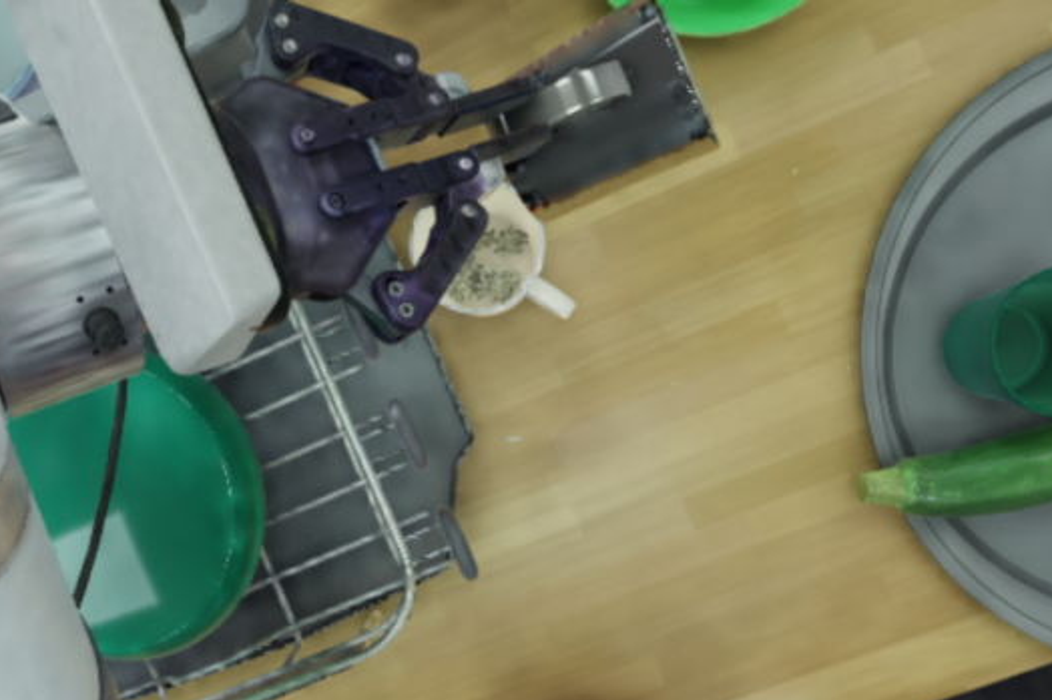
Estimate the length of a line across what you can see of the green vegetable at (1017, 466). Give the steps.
Real span ≈ 4.1 cm
Endpoints: (1010, 435), (1027, 509)
Span in the image = √((1027 - 1010)² + (509 - 435)²) = 76 px
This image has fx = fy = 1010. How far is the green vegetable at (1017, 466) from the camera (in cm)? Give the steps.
Depth = focal length × real span / span in the image = 1010 × 4.1 / 76 = 54.5 cm
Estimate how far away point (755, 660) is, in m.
0.60
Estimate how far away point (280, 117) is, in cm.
36.1
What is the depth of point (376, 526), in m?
0.61
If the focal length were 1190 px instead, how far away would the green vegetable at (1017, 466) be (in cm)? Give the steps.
Depth = focal length × real span / span in the image = 1190 × 4.1 / 76 = 64.2 cm
